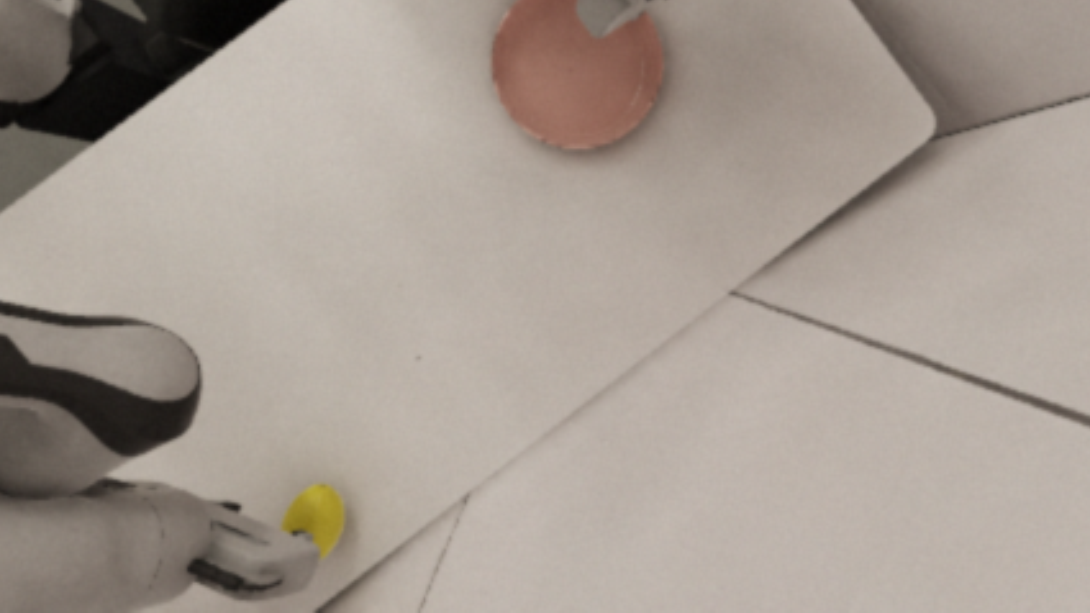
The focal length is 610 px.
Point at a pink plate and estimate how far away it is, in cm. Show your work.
Pixel: (627, 65)
Opposite edges: (500, 25), (650, 107)
Span in the image = sqrt((650 - 500)^2 + (107 - 25)^2) = 171 px
True span: about 19.5 cm
Depth = focal length * true span / span in the image = 610 * 19.5 / 171 = 69.6 cm
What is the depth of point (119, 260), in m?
0.70
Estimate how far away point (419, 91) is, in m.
0.71
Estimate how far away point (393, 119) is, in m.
0.71
